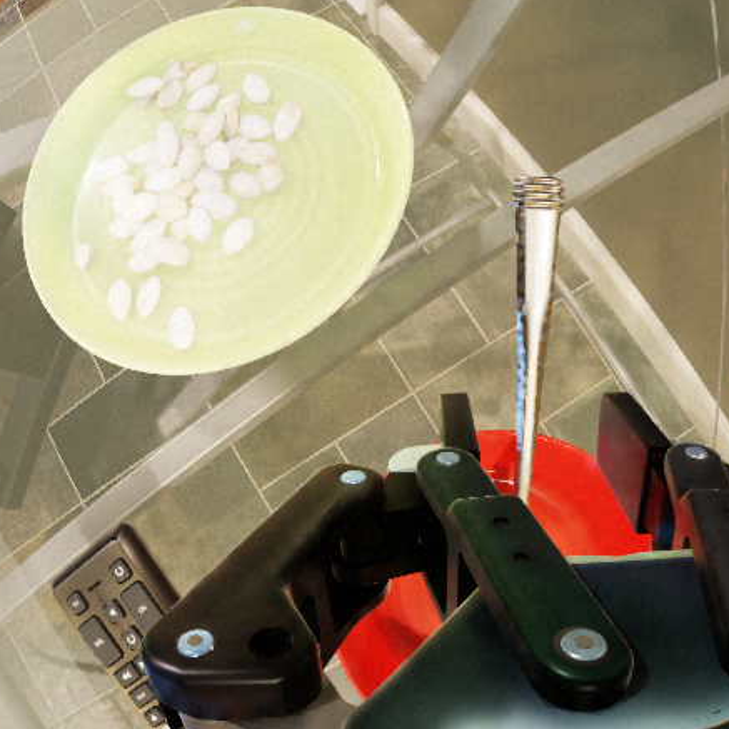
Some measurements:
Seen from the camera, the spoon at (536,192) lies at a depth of 18 cm.
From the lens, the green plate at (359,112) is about 29 cm away.
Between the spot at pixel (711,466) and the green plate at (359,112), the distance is 24 cm.
